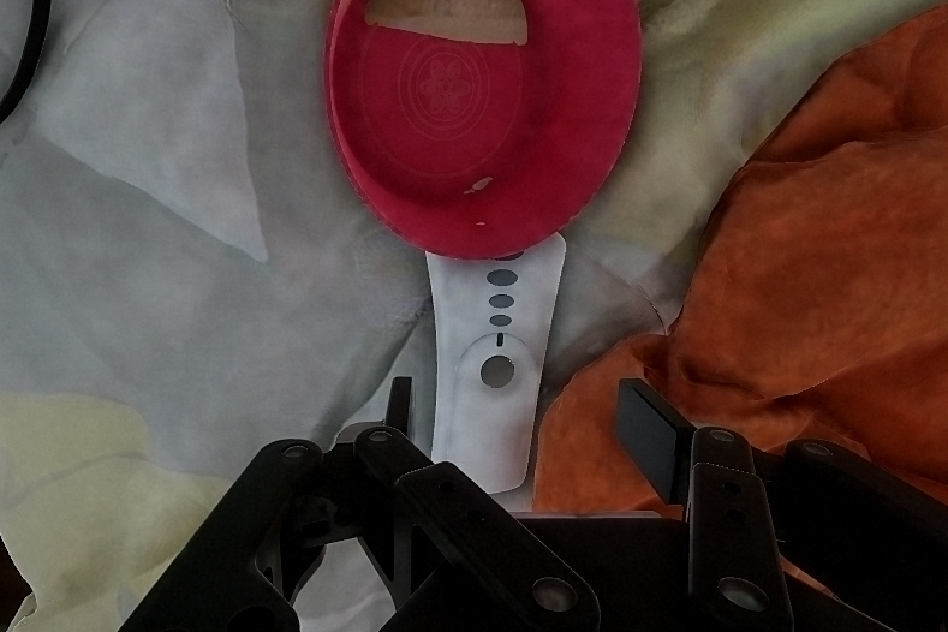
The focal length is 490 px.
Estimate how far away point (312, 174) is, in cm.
19.5
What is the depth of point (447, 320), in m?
0.204
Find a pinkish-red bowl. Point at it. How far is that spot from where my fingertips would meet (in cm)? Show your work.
Where the fingertips would meet: at (514, 399), depth ≈ 16.7 cm
Pinkish-red bowl: at (404, 97), depth ≈ 19.5 cm
Forward = object depth − fingertip depth = 19.5 − 16.7 = 2.8 cm
Right of the fingertips ≈ -4.0 cm
Down from the fingertips ≈ -11.4 cm
Distance = √(forward² + right² + down²) = √(2.8² + (-4.0)² + (-11.4)²) = 12.4 cm
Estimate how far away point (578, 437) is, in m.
0.188
